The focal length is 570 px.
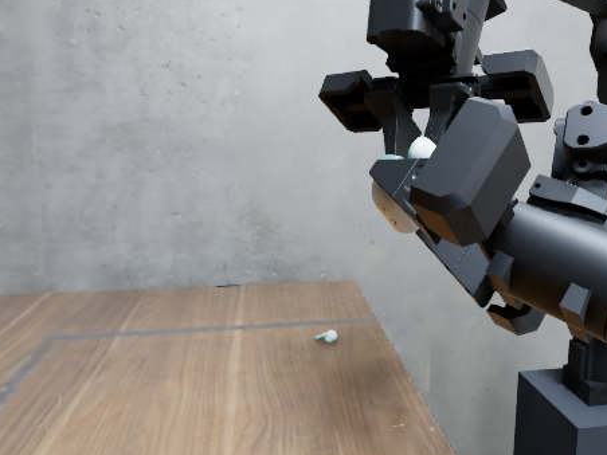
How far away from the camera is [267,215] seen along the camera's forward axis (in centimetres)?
110.3

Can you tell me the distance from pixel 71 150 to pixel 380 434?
2.505 ft

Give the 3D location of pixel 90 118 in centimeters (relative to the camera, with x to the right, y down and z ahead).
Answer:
(-37.1, -19.5, 105.3)

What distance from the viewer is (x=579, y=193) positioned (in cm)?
27.6

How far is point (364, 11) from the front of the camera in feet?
3.42

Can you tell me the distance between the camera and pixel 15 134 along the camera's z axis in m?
1.05

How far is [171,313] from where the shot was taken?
0.97 metres

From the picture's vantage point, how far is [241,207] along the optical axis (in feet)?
3.60

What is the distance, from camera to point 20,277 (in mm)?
1098

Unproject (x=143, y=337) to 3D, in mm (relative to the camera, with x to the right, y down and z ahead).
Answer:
(-229, 159, 870)

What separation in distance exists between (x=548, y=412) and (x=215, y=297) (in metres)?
0.60

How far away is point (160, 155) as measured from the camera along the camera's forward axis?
1071 millimetres

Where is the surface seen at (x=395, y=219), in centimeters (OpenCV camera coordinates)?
(6.0, -0.6, 35.8)

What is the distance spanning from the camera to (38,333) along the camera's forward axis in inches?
35.35
